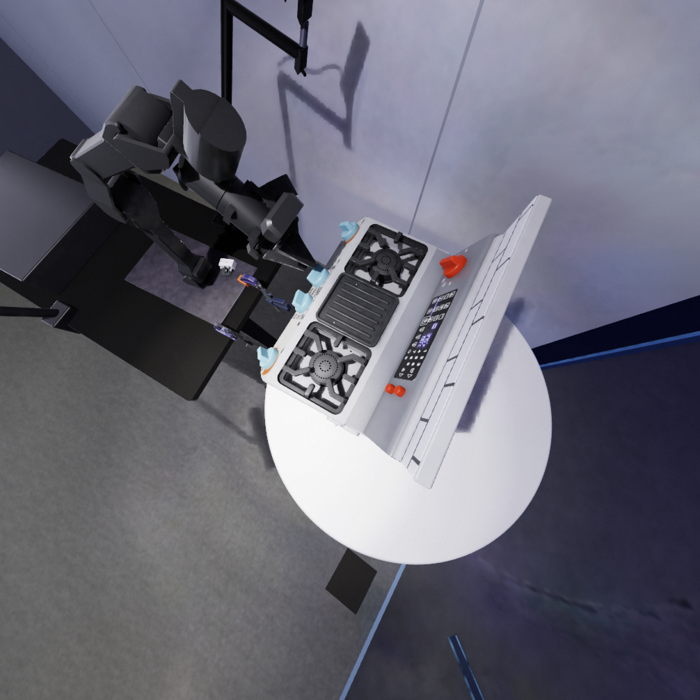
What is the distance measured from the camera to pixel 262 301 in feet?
6.480

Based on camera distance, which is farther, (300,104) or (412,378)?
(300,104)

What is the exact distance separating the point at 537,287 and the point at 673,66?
676 millimetres

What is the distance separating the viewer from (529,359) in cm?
72.4

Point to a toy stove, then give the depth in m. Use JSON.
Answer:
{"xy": [406, 346], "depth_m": 0.380}

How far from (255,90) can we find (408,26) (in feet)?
2.432

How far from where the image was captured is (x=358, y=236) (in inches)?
17.05

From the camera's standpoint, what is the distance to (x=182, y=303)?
0.733 m

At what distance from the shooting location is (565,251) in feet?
2.675

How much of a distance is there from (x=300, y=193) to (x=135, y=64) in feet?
3.537

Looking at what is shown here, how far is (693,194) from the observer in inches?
21.40

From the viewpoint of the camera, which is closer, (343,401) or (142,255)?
(343,401)

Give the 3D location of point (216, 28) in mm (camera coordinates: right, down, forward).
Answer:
(-503, -1214, 846)

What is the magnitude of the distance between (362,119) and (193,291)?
876 millimetres

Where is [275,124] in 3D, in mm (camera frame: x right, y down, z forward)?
(-347, -1066, 1056)

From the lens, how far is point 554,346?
1268mm

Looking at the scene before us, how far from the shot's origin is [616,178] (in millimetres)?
594
